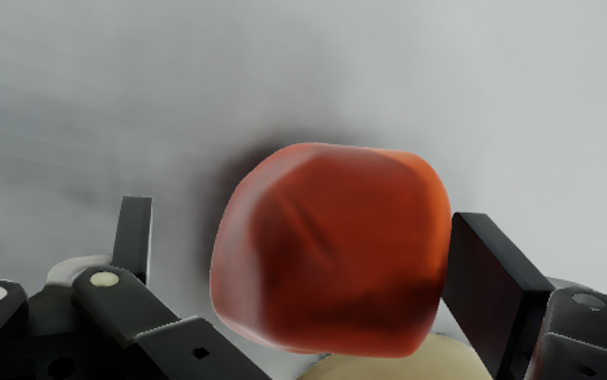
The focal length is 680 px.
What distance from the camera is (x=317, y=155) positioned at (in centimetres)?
15.6

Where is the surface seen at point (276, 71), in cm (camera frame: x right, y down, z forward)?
(-0.8, -3.0, 18.0)

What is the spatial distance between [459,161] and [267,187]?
79 millimetres

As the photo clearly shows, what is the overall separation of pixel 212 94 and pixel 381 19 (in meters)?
0.047

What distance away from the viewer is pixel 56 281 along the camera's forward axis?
0.393ft

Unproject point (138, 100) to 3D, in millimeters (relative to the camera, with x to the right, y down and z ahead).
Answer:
(-42, -23, 169)

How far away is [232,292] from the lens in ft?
0.542

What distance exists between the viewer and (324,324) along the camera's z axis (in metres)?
0.144

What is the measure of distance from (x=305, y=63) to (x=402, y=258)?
62mm

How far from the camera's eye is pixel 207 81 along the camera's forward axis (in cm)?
17.4

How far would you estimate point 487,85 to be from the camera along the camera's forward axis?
0.204m

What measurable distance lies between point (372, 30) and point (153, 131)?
0.203 ft

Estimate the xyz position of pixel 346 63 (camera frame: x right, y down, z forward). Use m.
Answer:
(0.010, -0.033, 0.186)

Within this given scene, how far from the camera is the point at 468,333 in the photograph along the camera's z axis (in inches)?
6.17

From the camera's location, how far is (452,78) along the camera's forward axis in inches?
7.85

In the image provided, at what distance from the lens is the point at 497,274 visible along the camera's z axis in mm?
146
